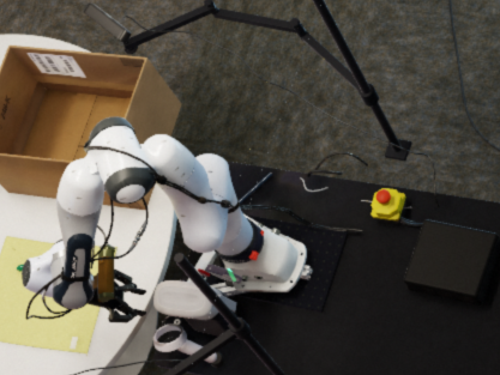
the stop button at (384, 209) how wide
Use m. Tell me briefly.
Probably around 0.09 m.

